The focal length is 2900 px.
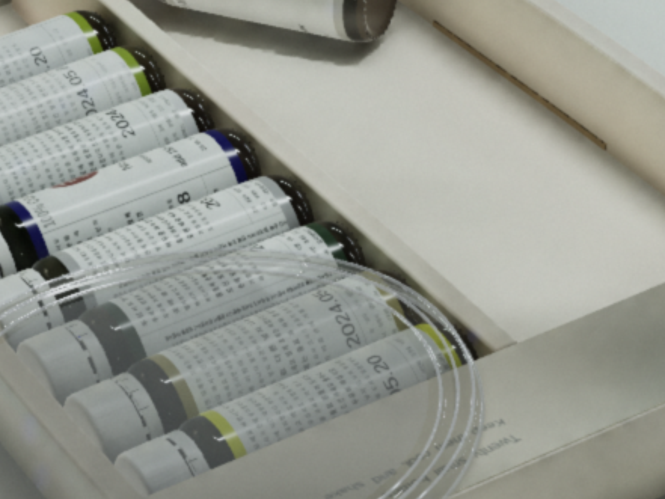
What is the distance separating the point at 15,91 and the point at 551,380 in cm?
17.9

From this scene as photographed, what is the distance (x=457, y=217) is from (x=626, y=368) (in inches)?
4.24

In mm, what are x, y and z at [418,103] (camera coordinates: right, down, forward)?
(22, -37, 738)

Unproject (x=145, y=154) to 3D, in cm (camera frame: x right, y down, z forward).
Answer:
(-4.4, -2.2, 68.0)

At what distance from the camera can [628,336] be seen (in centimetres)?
60.4

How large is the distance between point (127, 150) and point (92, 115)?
0.015m

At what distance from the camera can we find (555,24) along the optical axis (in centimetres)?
71.8

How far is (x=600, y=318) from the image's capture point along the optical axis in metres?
0.610

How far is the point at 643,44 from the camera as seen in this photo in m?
0.760

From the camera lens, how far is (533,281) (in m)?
0.669

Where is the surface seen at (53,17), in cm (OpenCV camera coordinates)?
(-7.4, -6.1, 77.0)

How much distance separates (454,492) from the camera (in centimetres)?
56.5

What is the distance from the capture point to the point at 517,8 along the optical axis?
0.731 m

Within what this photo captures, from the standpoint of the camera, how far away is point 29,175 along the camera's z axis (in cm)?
68.0

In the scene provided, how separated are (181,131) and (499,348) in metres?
0.124

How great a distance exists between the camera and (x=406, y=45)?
0.763 m
